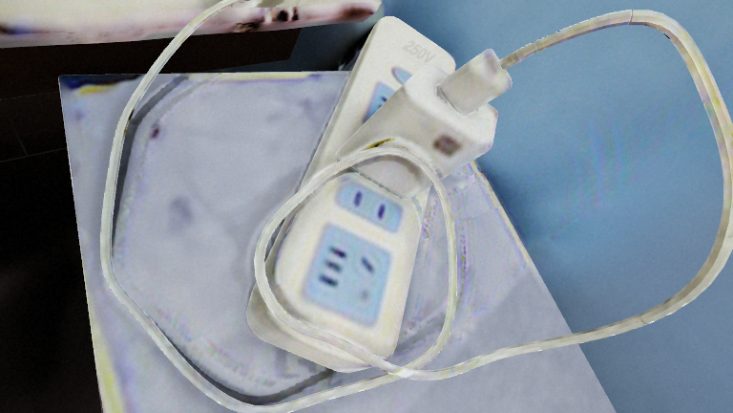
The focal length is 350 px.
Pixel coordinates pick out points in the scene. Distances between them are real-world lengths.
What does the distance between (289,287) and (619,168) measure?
0.688ft

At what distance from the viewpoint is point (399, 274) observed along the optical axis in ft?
0.50

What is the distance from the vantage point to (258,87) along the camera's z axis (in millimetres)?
204

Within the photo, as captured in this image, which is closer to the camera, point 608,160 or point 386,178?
point 386,178

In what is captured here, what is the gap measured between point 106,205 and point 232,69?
1.330 ft

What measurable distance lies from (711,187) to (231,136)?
260mm

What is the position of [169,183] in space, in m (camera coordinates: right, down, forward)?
(-0.091, -0.011, 0.161)

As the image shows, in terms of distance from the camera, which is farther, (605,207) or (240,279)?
(605,207)

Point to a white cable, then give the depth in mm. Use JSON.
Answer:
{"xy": [666, 25], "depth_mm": 92}

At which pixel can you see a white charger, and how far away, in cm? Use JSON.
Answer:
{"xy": [424, 110], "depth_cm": 12.3}

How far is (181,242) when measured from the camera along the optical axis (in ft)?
0.50

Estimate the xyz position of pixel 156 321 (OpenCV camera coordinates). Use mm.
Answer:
(-83, 46, 138)

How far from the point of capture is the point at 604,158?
0.22 m

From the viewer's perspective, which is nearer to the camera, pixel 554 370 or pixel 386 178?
pixel 386 178

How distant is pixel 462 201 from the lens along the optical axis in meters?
0.25

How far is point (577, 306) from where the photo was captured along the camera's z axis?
0.28 meters

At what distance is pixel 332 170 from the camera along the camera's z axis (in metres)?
0.14

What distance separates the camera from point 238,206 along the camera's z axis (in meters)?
0.17

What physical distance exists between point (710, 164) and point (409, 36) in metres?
0.18
